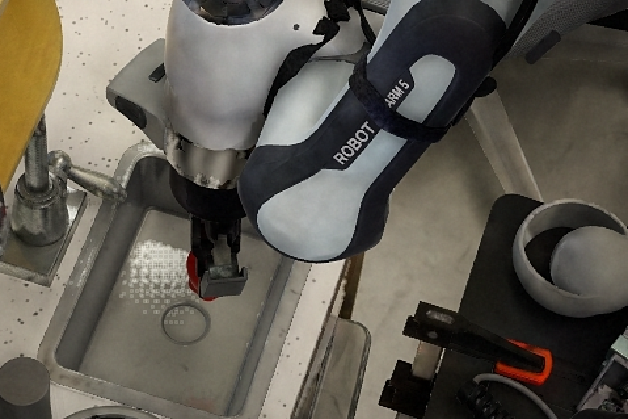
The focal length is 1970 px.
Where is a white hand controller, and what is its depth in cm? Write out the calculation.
Location: (580, 292)
Edges: (570, 198), (570, 316)
Size in the image = 316 - 198 = 118 px
Actual size: about 9.4 cm
Depth = focal length * actual size / size in the image = 1970 * 9.4 / 118 = 156.9 cm
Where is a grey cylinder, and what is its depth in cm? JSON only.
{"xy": [26, 390], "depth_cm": 150.7}
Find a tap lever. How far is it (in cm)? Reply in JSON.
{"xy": [87, 177], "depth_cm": 164.4}
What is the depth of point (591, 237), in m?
1.471
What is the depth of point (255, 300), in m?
1.710
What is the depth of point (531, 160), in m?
2.417
